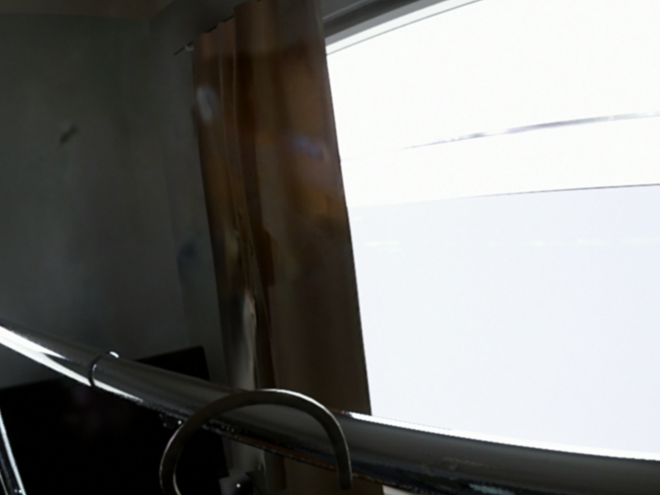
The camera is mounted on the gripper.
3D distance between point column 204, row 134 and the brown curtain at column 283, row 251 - 1.7 feet
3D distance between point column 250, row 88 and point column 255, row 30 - 0.6 feet
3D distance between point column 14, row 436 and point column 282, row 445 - 5.6 feet
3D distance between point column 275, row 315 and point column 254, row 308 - 0.4 feet
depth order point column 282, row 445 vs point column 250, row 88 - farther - point column 250, row 88
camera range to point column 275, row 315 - 4.7 feet
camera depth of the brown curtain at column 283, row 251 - 4.6 feet
